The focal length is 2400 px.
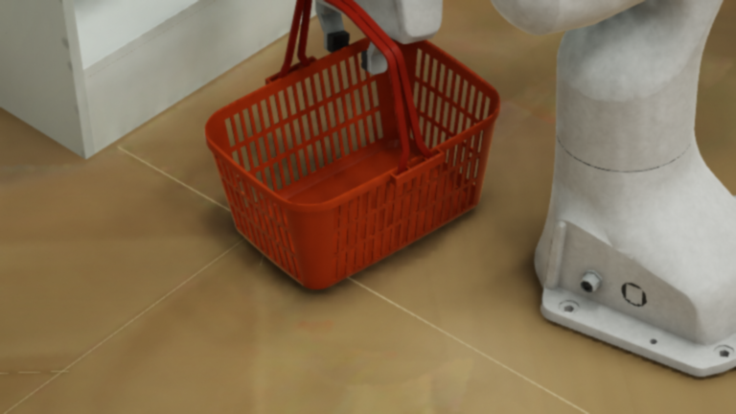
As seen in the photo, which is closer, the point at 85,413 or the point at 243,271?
the point at 85,413

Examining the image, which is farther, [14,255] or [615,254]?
[14,255]

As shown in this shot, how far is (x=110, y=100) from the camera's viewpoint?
214.0 centimetres

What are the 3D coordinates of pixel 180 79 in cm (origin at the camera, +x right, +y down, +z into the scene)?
(-17.2, -11.7, 219.9)

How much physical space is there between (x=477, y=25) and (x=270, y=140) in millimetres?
255

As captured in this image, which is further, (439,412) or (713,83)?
(713,83)

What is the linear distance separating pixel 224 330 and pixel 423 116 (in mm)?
284

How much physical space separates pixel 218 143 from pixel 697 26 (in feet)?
1.423

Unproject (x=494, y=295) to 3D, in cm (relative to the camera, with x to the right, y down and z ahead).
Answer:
(10.4, 7.3, 198.7)

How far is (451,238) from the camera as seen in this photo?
204.5 cm

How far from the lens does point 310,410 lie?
189.1 cm

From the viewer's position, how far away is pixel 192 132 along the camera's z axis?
217.3 cm

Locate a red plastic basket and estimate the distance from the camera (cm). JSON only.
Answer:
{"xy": [304, 228], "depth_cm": 193.2}

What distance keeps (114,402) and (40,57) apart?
36.4 cm

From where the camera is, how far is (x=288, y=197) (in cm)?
209.0

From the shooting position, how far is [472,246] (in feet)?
6.678

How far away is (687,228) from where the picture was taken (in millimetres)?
1893

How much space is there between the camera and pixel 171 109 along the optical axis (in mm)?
2201
